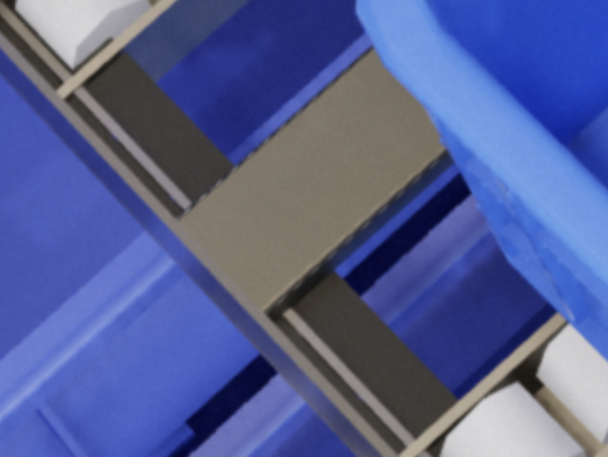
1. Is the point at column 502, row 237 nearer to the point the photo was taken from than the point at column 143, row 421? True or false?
True.
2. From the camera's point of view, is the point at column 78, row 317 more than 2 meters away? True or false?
False.
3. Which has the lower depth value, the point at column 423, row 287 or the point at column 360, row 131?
point at column 360, row 131
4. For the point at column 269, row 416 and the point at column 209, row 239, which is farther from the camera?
point at column 269, row 416
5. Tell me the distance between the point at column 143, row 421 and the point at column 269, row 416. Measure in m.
0.05
